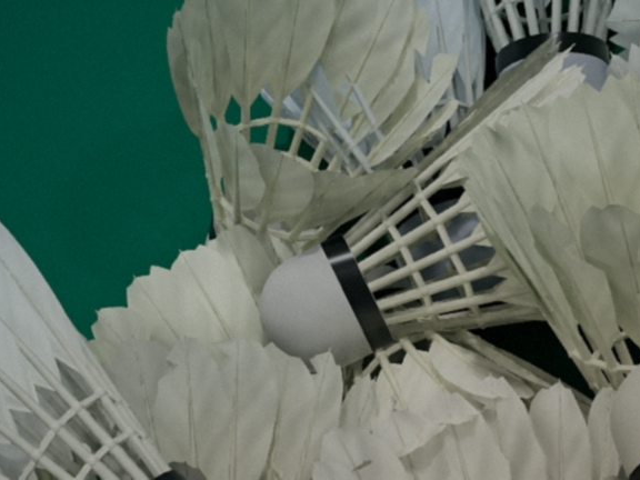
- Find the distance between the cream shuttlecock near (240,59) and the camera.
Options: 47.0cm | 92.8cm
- 47.0cm
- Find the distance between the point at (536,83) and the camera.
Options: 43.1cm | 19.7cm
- 43.1cm
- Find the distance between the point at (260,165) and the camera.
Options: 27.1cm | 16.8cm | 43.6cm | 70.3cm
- 43.6cm
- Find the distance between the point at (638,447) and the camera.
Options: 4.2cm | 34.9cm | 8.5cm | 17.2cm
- 34.9cm
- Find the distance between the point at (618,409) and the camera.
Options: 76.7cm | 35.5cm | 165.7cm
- 35.5cm
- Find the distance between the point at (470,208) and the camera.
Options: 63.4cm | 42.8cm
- 42.8cm
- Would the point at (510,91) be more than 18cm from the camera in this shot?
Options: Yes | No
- Yes
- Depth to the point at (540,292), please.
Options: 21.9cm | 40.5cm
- 40.5cm
